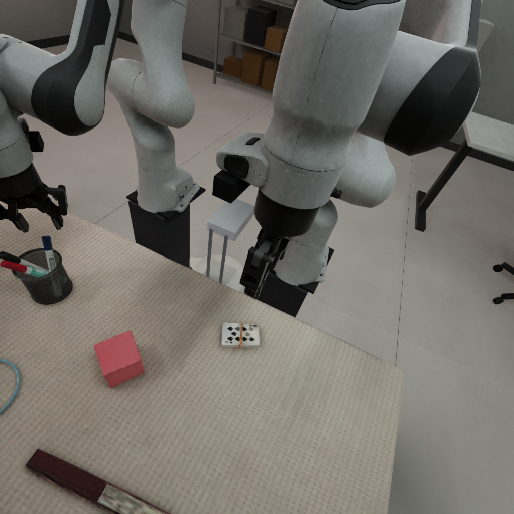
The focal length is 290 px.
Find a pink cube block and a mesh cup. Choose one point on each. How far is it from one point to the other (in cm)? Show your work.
Pink cube block: at (119, 366), depth ≈ 54.6 cm
Mesh cup: at (50, 289), depth ≈ 64.6 cm
Difference in the image plane ≈ 23.7 cm
Depth difference = 64.6 - 54.6 = 10.0 cm
Distance = √(difference in the image plane² + depth difference²) = √(23.7² + 10.0²) = 25.7 cm
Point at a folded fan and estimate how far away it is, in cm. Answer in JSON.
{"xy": [44, 468], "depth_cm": 47.6}
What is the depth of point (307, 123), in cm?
24.4
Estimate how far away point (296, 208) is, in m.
0.305
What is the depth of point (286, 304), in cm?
89.9
